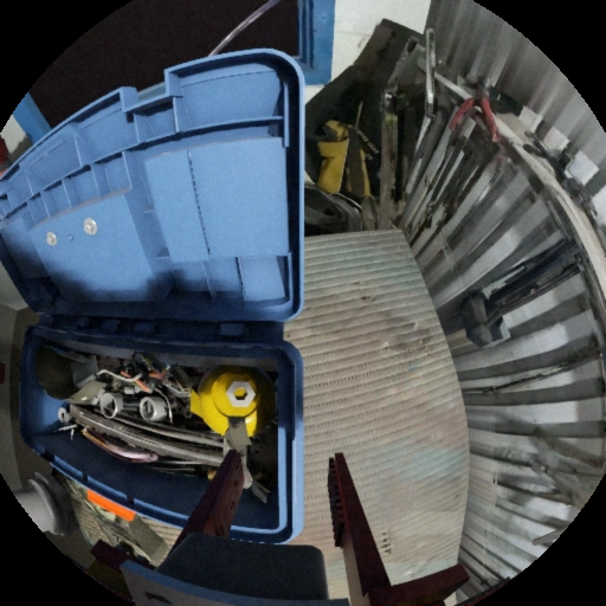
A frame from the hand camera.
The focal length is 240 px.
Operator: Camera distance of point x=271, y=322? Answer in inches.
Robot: about 6.9 inches
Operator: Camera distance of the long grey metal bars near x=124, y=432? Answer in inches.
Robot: about 6.9 inches
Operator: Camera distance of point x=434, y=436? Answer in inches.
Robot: about 9.4 inches
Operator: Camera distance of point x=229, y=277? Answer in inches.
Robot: about 7.0 inches
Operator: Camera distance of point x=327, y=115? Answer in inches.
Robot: about 17.7 inches
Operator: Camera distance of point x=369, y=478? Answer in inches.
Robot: about 8.9 inches
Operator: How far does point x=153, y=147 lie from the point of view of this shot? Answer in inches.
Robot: about 4.1 inches
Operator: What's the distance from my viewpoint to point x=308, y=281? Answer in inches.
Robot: about 12.1 inches
